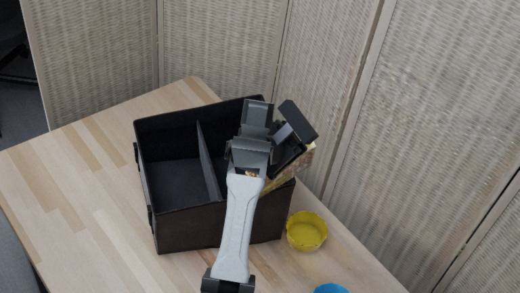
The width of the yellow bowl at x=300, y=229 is 0.12 m.
